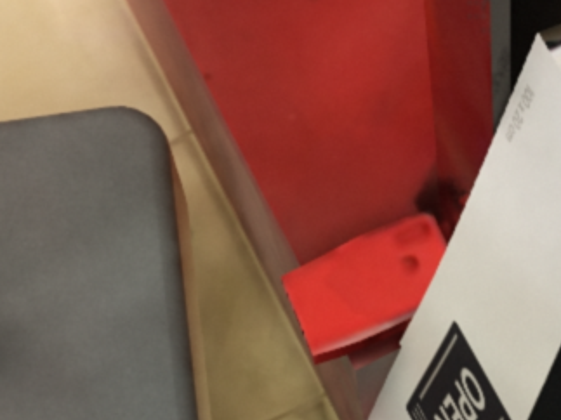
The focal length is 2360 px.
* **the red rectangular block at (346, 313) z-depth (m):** 2.25
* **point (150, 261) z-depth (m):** 2.53
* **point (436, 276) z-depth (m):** 2.12
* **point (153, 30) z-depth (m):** 2.72
